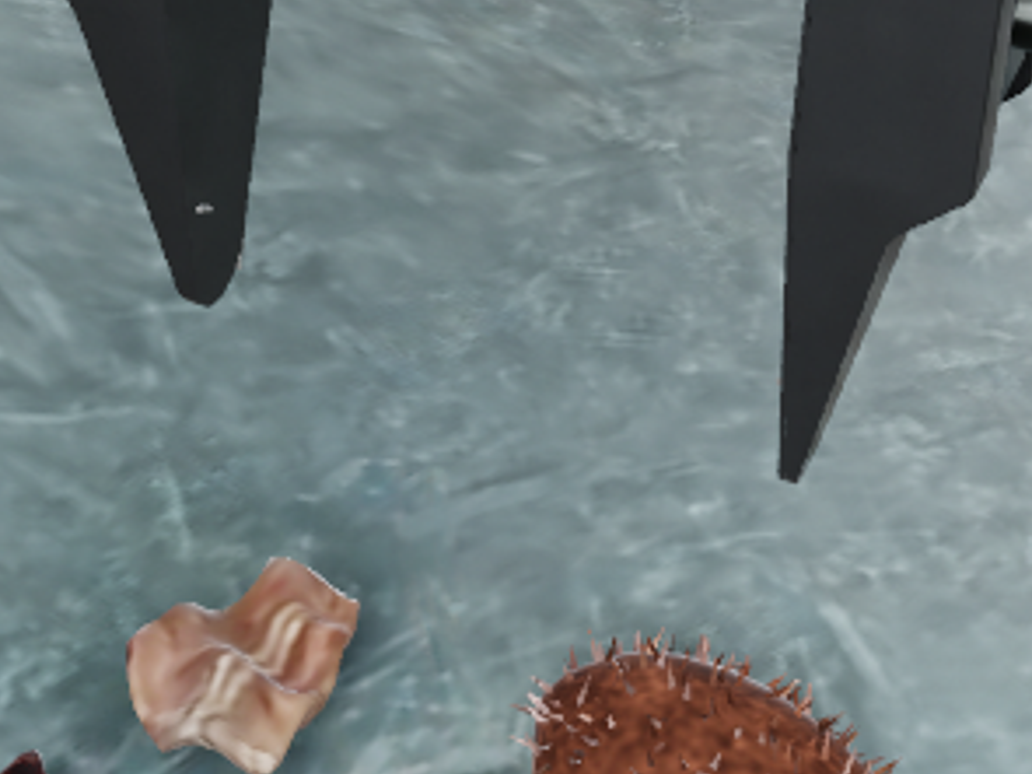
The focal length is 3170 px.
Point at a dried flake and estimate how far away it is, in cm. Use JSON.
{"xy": [190, 663], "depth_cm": 31.6}
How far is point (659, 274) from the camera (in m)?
0.390
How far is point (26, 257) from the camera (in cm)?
37.6
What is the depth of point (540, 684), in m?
0.325
